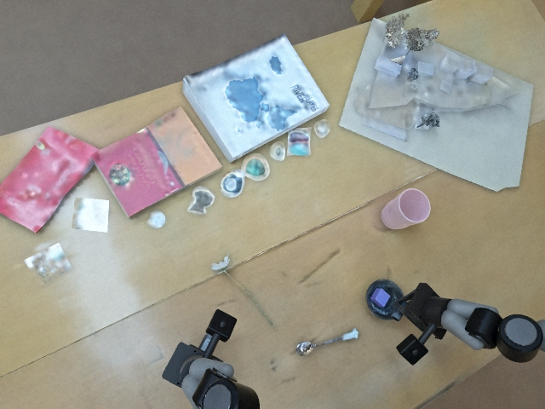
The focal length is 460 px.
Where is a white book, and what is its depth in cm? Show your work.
Pixel: (244, 122)
Edge pixels: (202, 121), (305, 66)
Size in the image = √((305 − 202)² + (121 − 66)²) = 117 px
True size ≈ 28.6 cm
Depth = focal length × true size ÷ size in the image = 460 × 28.6 ÷ 117 = 112.4 cm
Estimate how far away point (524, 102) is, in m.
1.276
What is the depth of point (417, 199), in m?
1.031
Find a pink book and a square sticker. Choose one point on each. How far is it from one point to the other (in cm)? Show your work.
Pink book: pixel (133, 169), depth ≈ 95.2 cm
Square sticker: pixel (297, 135), depth ≈ 108.4 cm
Gap in the image plane ≈ 36.2 cm
Depth gap = 108.4 − 95.2 = 13.2 cm
Distance = √(gap in the image plane² + depth gap²) = √(36.2² + 13.2²) = 38.5 cm
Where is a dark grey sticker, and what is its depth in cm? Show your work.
Pixel: (201, 201)
Edge pixels: (196, 214), (206, 187)
Size in the image = √((206 − 196)² + (214 − 187)²) = 29 px
True size ≈ 6.4 cm
Depth = focal length × true size ÷ size in the image = 460 × 6.4 ÷ 29 = 101.5 cm
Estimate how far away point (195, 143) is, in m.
1.003
